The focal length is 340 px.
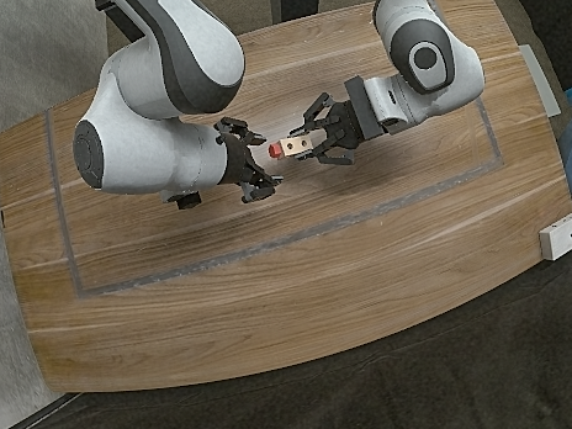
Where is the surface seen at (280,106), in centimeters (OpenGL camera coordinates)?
(-1.0, 22.7, -69.5)

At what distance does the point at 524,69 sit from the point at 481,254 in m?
0.495

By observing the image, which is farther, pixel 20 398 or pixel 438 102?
pixel 20 398

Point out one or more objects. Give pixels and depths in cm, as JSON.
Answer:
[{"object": "white power strip", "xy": [566, 236], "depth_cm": 64.4}]

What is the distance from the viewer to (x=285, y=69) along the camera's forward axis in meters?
0.696

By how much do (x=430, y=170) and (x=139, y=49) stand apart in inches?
24.40

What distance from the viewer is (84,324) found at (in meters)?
0.693

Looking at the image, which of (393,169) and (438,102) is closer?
(438,102)

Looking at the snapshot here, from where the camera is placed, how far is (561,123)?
156.4cm

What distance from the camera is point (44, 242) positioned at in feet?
2.279

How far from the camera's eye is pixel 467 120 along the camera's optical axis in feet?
2.276

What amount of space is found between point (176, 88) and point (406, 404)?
1.712 feet

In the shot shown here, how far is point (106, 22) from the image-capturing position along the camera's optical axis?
157.6cm

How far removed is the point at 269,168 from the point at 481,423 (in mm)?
590

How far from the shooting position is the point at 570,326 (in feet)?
1.403

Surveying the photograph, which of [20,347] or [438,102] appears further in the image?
[20,347]

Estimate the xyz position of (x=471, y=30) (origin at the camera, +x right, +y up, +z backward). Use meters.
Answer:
(0.493, 0.446, -0.695)

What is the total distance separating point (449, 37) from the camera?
37.4 centimetres
